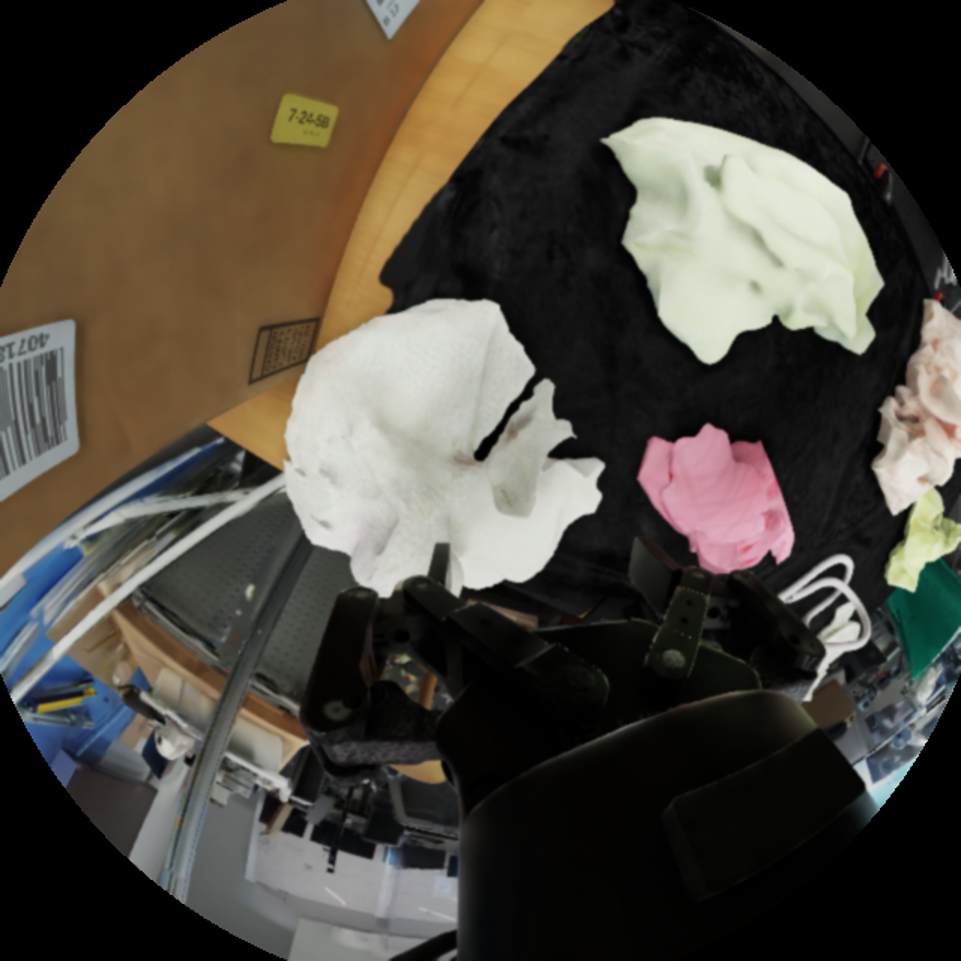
the peach cloth seen at (x=882, y=469) forward offset from the jaw tips along the tool axis (centimetres): 4
the pale green cloth seen at (x=695, y=236) forward offset from the jaw tips along the tool axis (centimetres): 3
the pink cloth seen at (x=713, y=517) forward offset from the jaw tips along the tool axis (centimetres): 10
